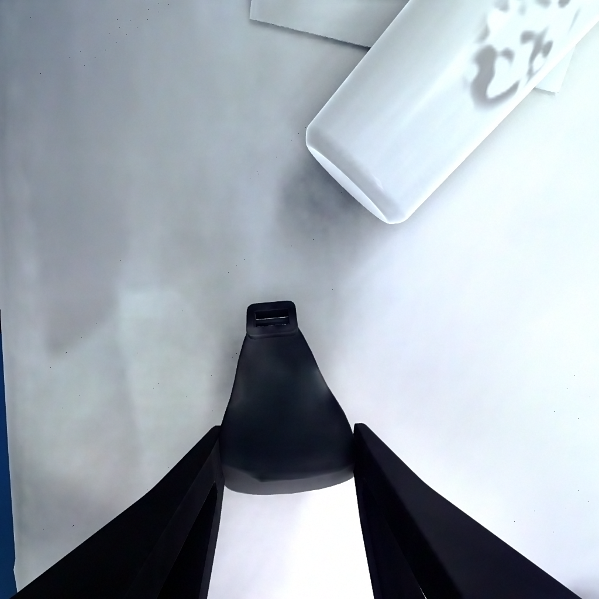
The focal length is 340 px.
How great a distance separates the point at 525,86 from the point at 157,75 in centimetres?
9.4

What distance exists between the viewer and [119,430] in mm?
132

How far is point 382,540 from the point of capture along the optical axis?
3.24 inches

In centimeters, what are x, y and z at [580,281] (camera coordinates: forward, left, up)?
(12.1, -10.0, 0.6)

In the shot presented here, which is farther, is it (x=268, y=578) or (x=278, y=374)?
(x=268, y=578)

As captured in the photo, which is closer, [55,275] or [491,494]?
[55,275]

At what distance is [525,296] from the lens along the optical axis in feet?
0.400

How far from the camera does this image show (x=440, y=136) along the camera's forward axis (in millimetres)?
72

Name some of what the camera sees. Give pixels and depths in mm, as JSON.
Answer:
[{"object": "white glue bottle", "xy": [460, 66], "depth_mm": 67}]

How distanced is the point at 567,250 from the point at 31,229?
0.178 meters

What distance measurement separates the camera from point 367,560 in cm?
8.6

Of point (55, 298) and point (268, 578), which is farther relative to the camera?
point (268, 578)

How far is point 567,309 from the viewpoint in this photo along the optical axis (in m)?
0.124

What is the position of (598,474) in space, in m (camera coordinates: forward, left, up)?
(0.148, -0.130, -0.076)

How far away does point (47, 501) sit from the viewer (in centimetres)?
14.1

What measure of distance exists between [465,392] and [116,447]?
0.456ft

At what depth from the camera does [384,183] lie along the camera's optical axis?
0.075 metres
